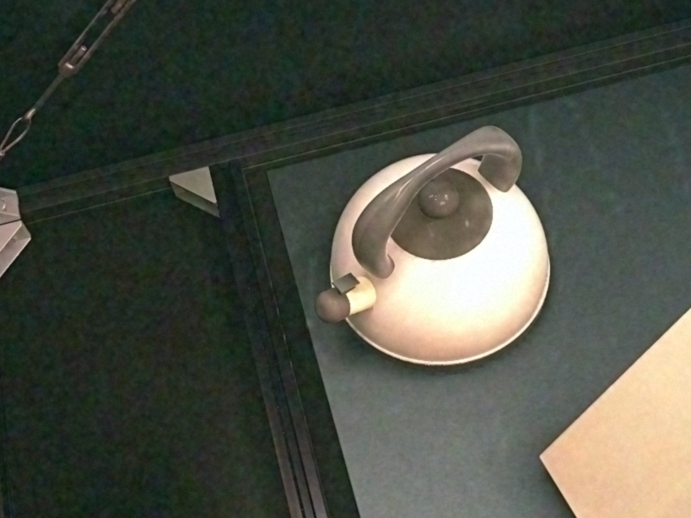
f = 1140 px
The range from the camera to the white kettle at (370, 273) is 59.8 cm.
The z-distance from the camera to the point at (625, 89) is 72.9 cm.
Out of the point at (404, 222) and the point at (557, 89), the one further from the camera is the point at (557, 89).
